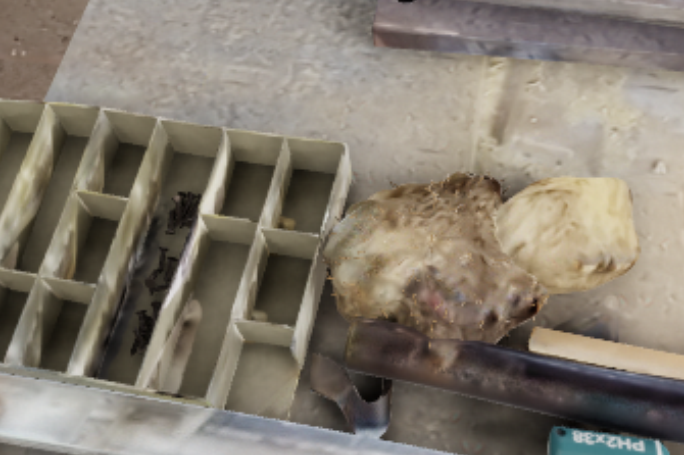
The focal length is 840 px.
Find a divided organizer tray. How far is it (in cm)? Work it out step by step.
Position in the image: (80, 235)
Edges: (98, 387), (144, 114)
Apparent size = sqrt((144 - 98)**2 + (387 - 114)**2) = 277 px
Physical size ~ 17.2 cm
Distance from the camera = focal length * physical size / apparent size = 840 * 17.2 / 277 = 52.2 cm
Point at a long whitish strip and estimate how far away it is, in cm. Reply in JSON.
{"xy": [143, 431], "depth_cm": 44.5}
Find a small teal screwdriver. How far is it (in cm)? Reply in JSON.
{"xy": [566, 447], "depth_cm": 41.4}
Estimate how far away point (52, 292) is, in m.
0.50
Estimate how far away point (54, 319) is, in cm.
50.5
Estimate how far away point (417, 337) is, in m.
0.46
